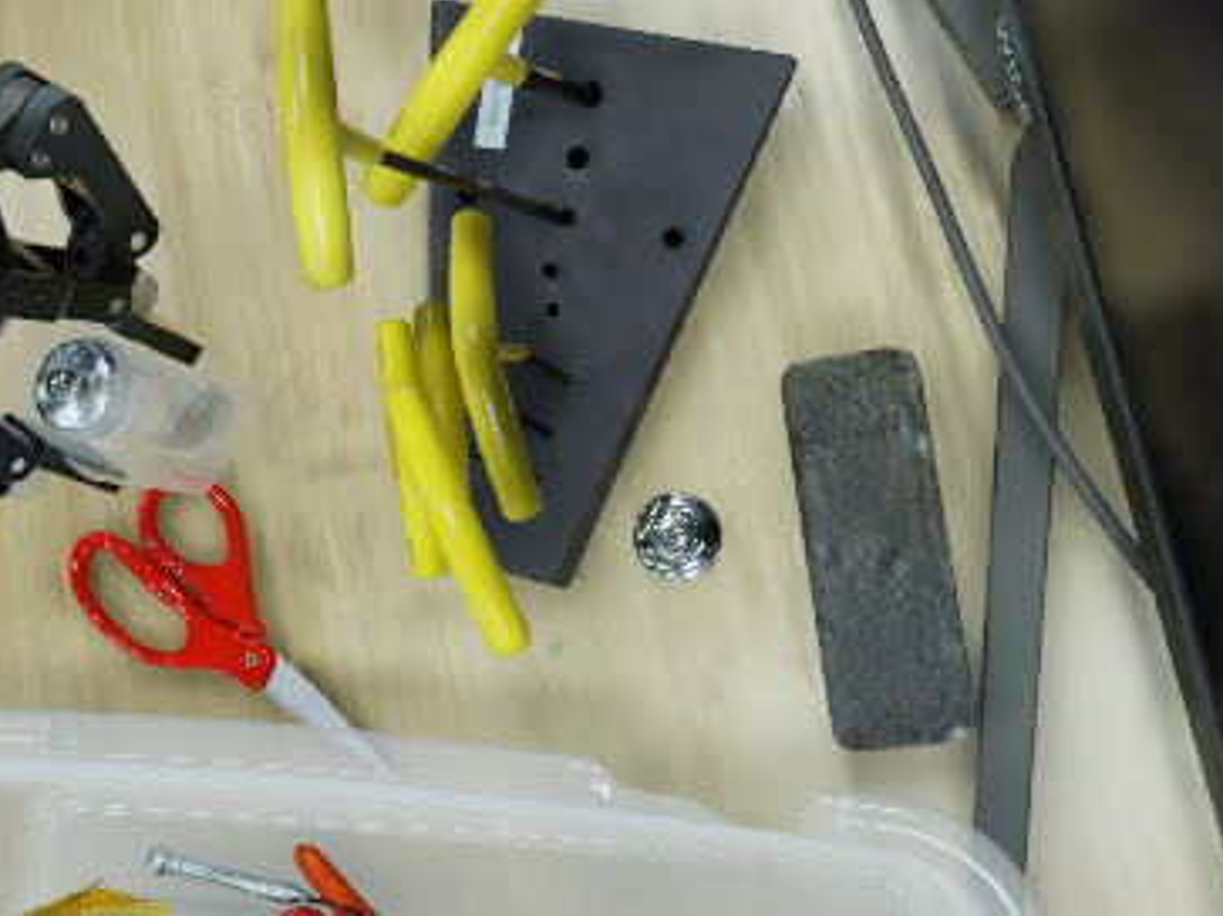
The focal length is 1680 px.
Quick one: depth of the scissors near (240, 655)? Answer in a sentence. The camera's distance to the scissors near (240, 655) comes out to 0.627 m.
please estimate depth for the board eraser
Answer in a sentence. From the lens, the board eraser is about 0.538 m away.
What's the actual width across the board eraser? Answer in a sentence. From the image, the width of the board eraser is estimated at 0.045 m.
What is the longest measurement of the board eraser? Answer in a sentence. Physically, the board eraser is about 0.128 m in length.
